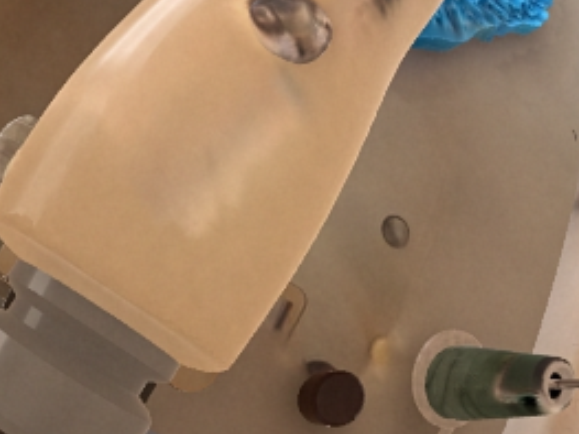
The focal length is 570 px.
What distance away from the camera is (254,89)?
169 mm

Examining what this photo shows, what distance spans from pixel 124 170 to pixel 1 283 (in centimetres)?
17.5

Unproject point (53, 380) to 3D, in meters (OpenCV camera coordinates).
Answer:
(-0.067, 0.048, 0.150)

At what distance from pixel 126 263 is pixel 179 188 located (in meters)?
0.026

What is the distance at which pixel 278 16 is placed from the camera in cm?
17.6

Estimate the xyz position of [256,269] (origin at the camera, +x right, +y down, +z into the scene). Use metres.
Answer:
(-0.010, 0.016, 0.170)

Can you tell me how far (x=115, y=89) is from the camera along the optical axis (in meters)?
0.160

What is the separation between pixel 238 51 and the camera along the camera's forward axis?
170mm

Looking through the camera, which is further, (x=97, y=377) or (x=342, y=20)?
(x=342, y=20)

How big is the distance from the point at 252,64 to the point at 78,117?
56mm

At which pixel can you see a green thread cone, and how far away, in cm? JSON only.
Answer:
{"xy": [507, 373], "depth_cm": 33.3}

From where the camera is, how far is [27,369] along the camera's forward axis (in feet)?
0.488

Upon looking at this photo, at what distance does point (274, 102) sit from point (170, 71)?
33 mm

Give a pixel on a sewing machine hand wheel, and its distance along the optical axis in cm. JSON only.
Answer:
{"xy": [73, 355], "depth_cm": 16.2}

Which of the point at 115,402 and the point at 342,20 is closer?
the point at 115,402

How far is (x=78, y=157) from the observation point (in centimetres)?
15.3

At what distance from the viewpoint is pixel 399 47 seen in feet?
0.761

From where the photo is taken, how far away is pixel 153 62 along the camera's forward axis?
0.164m

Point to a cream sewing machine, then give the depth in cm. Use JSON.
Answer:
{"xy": [100, 201], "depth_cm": 15.0}
